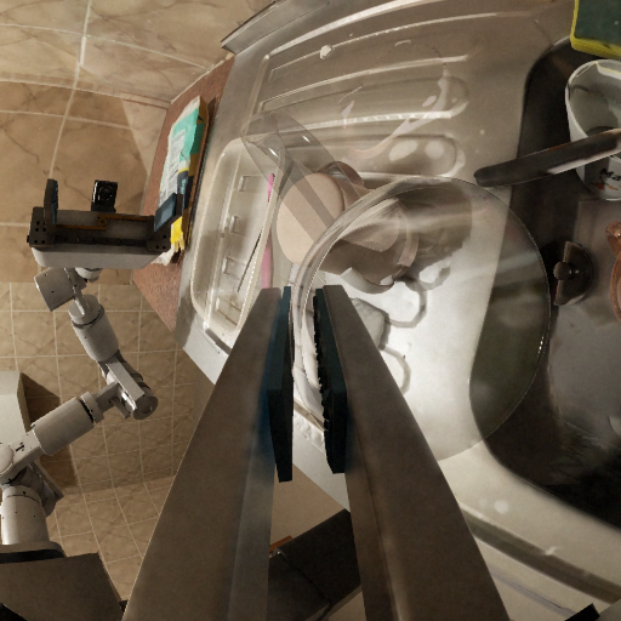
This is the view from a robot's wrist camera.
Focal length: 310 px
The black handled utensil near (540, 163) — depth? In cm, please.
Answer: Roughly 15.5cm from the viewpoint.
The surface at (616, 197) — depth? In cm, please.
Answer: Roughly 16.8cm from the viewpoint.
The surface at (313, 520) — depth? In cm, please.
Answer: Roughly 156.9cm from the viewpoint.
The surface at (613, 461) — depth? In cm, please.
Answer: Roughly 17.3cm from the viewpoint.
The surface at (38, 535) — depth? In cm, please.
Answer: Roughly 26.9cm from the viewpoint.
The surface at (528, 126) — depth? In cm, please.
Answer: Roughly 18.0cm from the viewpoint.
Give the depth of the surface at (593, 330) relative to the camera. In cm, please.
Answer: Close to 20.7cm.
